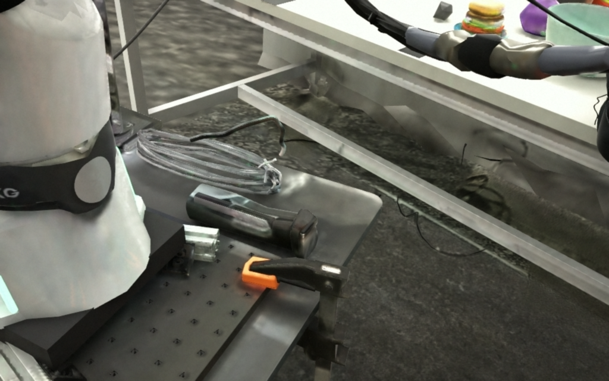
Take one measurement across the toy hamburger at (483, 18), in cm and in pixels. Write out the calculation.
Real size ≈ 6.8 cm
Edges: (465, 17), (503, 21)
Size in the image = sqrt((503 - 465)^2 + (21 - 17)^2) = 38 px
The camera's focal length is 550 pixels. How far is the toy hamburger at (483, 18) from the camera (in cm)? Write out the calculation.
Depth = focal length * real size / size in the image = 550 * 6.8 / 38 = 98.4 cm
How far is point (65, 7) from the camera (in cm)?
35.2
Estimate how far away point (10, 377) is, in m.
0.415
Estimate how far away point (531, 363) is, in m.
1.401
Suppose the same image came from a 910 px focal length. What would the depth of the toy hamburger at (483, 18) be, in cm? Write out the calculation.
Depth = focal length * real size / size in the image = 910 * 6.8 / 38 = 162.8 cm
